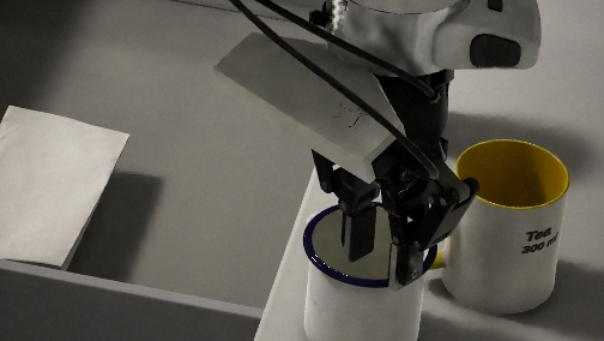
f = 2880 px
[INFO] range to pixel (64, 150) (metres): 2.44
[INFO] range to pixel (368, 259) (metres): 2.05
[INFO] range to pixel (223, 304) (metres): 2.25
